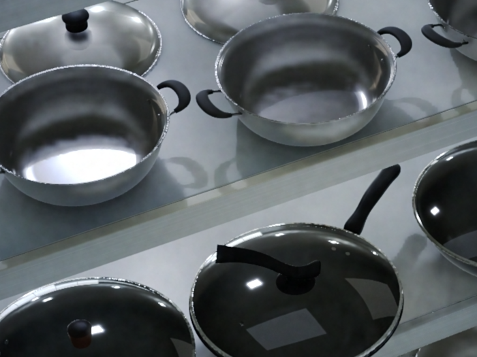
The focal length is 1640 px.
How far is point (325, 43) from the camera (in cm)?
241.8
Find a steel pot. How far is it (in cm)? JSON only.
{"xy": [112, 123], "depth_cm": 233.9}
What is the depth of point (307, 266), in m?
2.511
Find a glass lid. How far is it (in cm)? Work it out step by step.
Location: (326, 283)
Opposite edges: (189, 298), (403, 298)
Apparent size = 403 − 189 = 214 px
Real size ≈ 32.9 cm
Depth = focal length × real size ÷ apparent size = 1640 × 32.9 ÷ 214 = 252.1 cm
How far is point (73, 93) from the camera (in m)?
2.339
